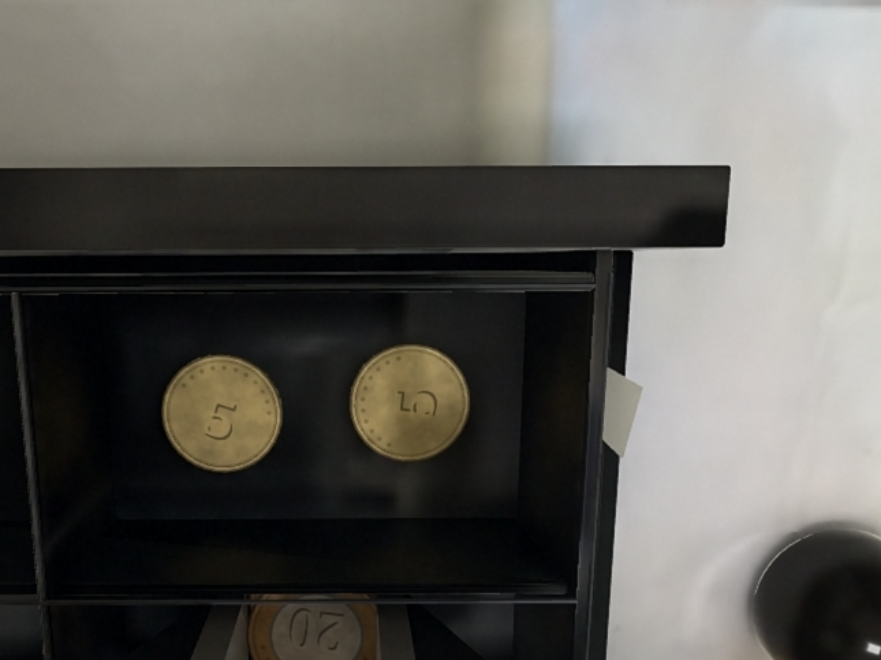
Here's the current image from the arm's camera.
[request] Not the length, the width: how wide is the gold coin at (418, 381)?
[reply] 2.7 cm.
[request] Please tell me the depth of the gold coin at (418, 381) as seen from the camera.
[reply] 14.8 cm.
